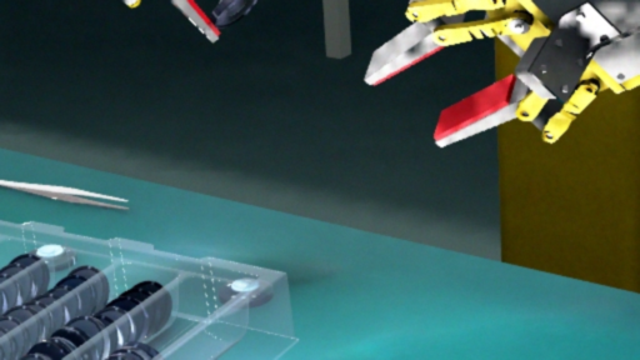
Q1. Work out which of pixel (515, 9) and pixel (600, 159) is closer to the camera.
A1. Pretty sure it's pixel (515, 9).

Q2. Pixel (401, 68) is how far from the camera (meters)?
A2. Somewhere near 1.02 m.

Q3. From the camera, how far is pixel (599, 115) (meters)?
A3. Close to 1.57 m.

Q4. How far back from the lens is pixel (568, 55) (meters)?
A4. Approximately 0.94 m.

